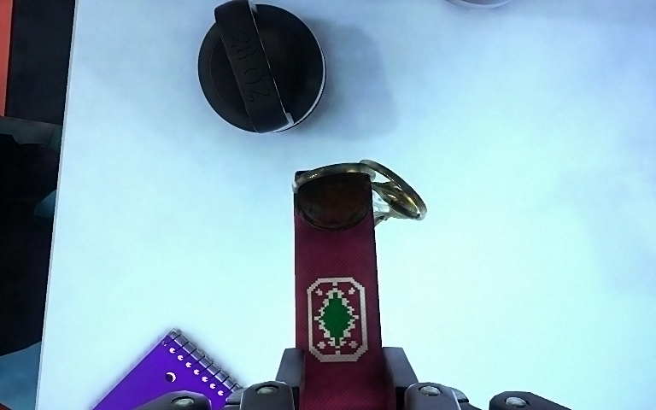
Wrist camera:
Can you tell how far the point at 378,26 is from the camera?
(1) 0.327 m (2) 0.646 m (3) 0.166 m (4) 1.274 m
Answer:
(1) 0.327 m
Is the separation between the point at 181,186 and the camera under 0.18 m?
(1) Yes (2) No
Answer:
(2) No
Depth check: which is nearer the camera, the point at 268,141 or the keys at 330,342?
(1) the keys at 330,342 (2) the point at 268,141
Answer:
(1) the keys at 330,342
What distance is the point at 443,61 from the camera at?
(1) 0.331 m (2) 0.973 m (3) 0.568 m (4) 0.193 m
Answer:
(1) 0.331 m
In this picture, how far from the camera is the point at 67,366?
(1) 0.378 m (2) 0.185 m (3) 0.773 m (4) 0.090 m
Answer:
(1) 0.378 m
What's the distance from my viewpoint to the point at 649,201?
(1) 0.348 m (2) 1.283 m (3) 0.668 m (4) 0.181 m
Answer:
(1) 0.348 m
how far away is the point at 268,141 from the keys at 330,342
(1) 0.141 m (2) 0.207 m
Answer:
(2) 0.207 m
